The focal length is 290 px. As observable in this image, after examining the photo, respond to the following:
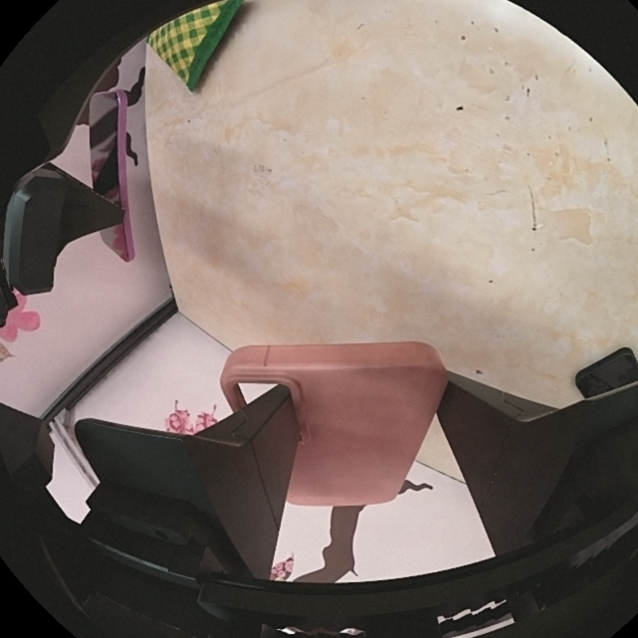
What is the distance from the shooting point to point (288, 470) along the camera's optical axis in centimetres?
8.2

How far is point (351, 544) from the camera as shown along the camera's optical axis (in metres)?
0.42

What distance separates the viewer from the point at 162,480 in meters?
0.04

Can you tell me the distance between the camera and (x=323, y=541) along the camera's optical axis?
0.43 m

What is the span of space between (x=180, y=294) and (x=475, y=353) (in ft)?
1.85

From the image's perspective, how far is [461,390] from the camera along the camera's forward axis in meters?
0.08

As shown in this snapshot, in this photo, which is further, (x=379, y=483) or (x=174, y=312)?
(x=174, y=312)

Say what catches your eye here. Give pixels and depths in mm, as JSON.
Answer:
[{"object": "pink phone case", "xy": [397, 403], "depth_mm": 91}, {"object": "black phone", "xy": [107, 135], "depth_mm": 147}]

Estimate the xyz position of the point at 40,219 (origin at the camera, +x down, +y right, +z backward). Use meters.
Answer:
(-0.045, -0.135, -0.088)

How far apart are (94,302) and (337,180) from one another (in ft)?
1.79

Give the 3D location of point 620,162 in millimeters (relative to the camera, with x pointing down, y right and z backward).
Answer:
(-111, 210, -101)

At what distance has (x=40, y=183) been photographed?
8.0 cm

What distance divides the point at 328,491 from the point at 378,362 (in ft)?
0.37

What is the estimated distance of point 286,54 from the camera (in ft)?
0.60

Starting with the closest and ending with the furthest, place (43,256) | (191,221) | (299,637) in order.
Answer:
1. (299,637)
2. (43,256)
3. (191,221)

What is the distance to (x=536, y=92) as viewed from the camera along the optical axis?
0.369 ft

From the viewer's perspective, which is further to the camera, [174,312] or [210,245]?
[174,312]

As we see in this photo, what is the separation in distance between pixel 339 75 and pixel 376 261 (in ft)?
0.59
